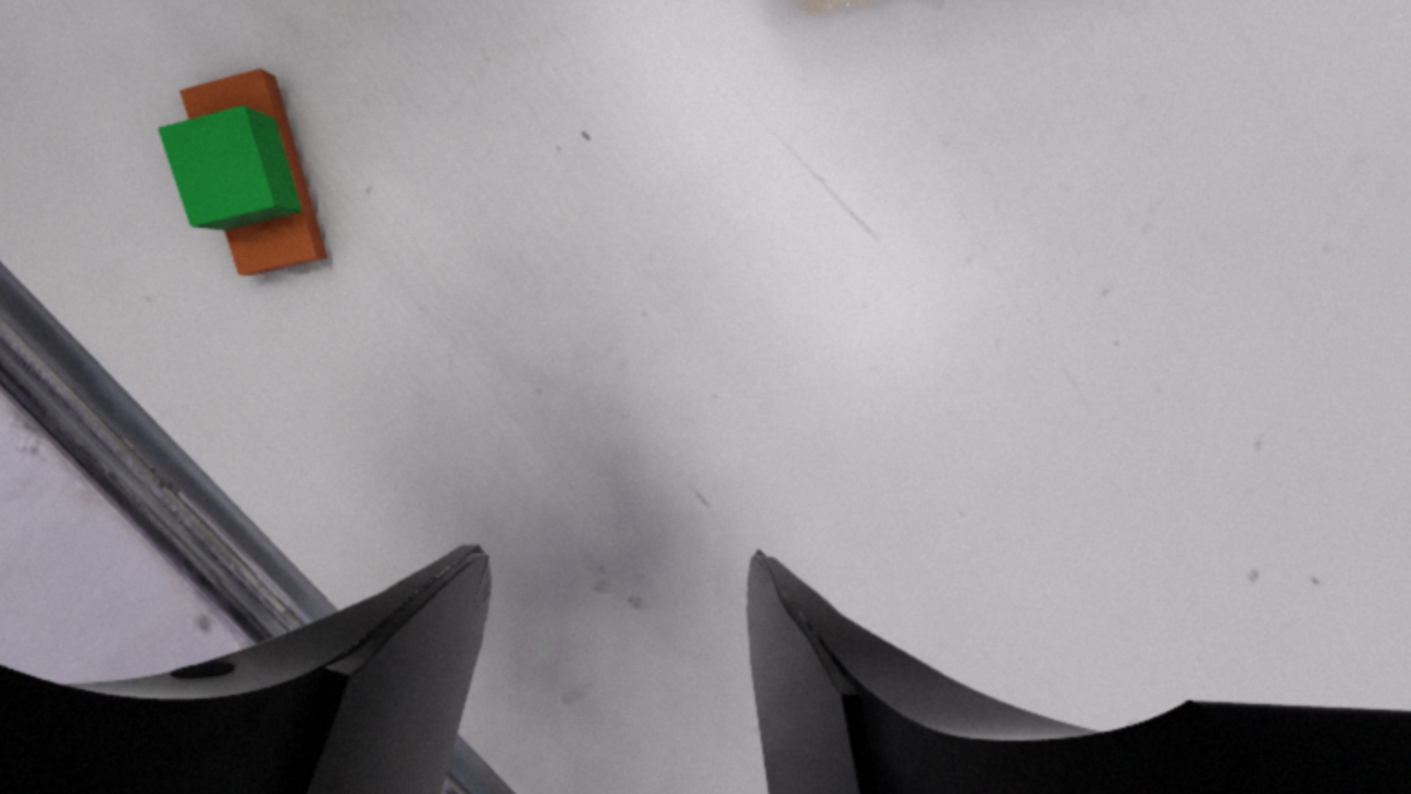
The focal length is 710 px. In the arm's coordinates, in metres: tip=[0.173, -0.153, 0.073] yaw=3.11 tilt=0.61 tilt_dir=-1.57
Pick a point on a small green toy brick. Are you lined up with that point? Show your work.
Small green toy brick: at (243, 170)
Where the gripper would land if it went straight down: (646, 413)
Offset right in the image ~ -0.136 m
Offset up in the image ~ 0.084 m
Image right, in the arm's axes = (cos(yaw), sin(yaw)) = (cos(3.11), sin(3.11)) = (-1.000, 0.032)
Image up, in the arm's axes = (-sin(yaw), cos(yaw)) = (-0.032, -1.000)
Move = offset right * image right + offset up * image up = -0.136 * (-1.000, 0.032) + 0.084 * (-0.032, -1.000) = (0.133, -0.088) m
Target = tip + move = (0.173, -0.153) + (0.133, -0.088) = (0.306, -0.241) m
Length of the move = sqrt(0.133**2 + (-0.088)**2) = 0.159 m
Lined up (within 0.02 m)? 0.159 >= 0.02, so no
